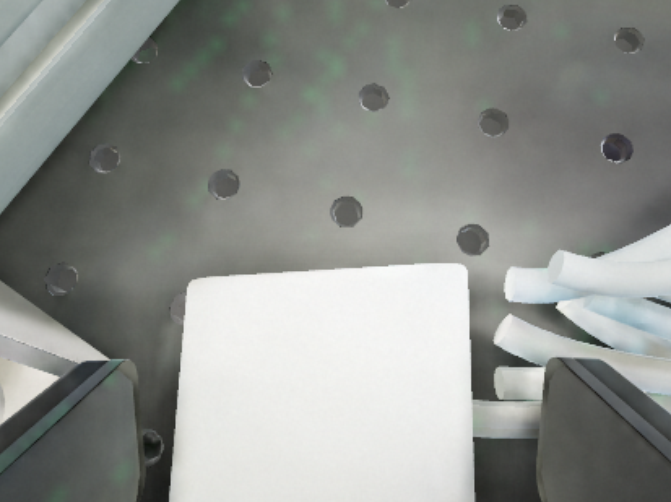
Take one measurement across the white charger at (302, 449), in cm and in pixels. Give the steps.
True span ~ 4.0 cm
Edges: (174, 454), (472, 444)
Apparent span = sqrt((472 - 174)**2 + (454 - 444)**2) = 298 px
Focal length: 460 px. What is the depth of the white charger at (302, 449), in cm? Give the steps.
Depth = focal length * true span / apparent span = 460 * 4.0 / 298 = 6.2 cm
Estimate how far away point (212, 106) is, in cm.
9.6
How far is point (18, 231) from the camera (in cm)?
9.0
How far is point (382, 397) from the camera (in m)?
0.063
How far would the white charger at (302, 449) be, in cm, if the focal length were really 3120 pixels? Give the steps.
Depth = focal length * true span / apparent span = 3120 * 4.0 / 298 = 41.9 cm
